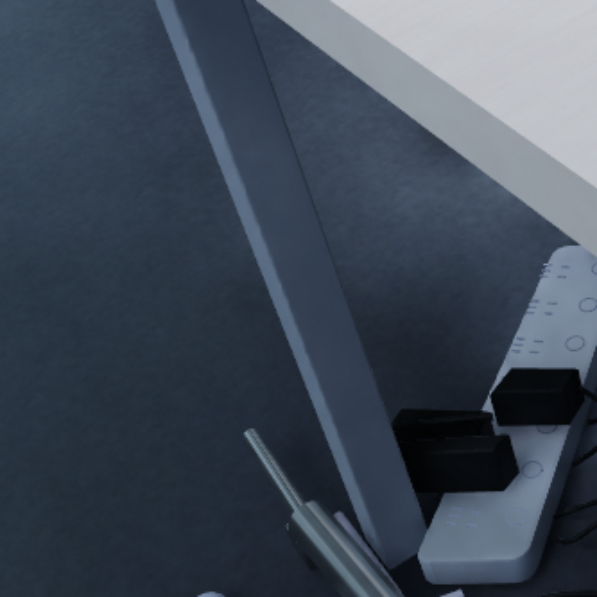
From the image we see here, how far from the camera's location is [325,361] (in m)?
1.06

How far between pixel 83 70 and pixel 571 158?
1.54 meters

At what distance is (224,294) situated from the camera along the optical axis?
149.3 centimetres

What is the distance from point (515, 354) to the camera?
4.246 ft

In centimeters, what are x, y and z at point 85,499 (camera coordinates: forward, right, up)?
(135.6, -18.0, -16.9)

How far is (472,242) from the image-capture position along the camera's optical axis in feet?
4.76

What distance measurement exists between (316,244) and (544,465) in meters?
0.32

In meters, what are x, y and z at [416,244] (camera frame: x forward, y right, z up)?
(1.470, 0.111, 0.051)

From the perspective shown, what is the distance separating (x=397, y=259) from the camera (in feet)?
4.80

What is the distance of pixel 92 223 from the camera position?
1.63 m

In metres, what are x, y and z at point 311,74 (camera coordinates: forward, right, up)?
(1.712, 0.014, 0.247)

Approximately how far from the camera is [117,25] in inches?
74.39

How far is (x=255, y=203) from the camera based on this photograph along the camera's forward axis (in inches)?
37.85

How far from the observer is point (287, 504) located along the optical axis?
1235mm
